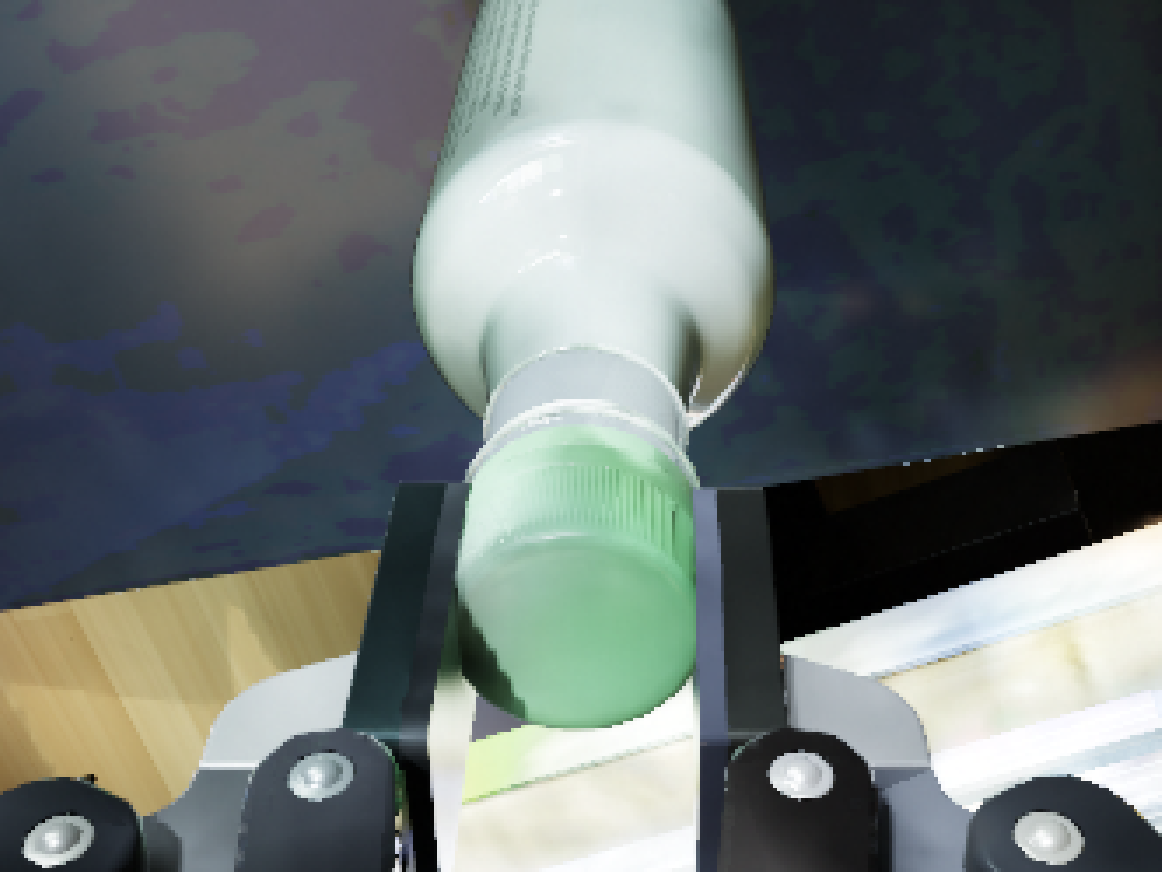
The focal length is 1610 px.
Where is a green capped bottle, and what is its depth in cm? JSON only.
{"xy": [586, 71], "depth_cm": 21.5}
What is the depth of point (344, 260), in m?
0.435
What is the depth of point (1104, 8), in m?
0.395
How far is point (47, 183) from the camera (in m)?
0.424
